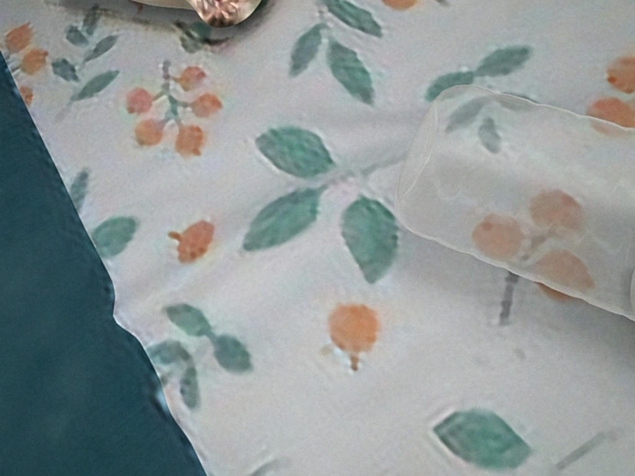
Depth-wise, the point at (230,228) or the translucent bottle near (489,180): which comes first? translucent bottle near (489,180)
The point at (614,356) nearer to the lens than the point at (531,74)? yes
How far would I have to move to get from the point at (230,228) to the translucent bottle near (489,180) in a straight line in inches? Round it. 5
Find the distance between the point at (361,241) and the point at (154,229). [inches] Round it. 5
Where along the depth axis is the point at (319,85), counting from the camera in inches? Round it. 9
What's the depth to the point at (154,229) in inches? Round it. 9
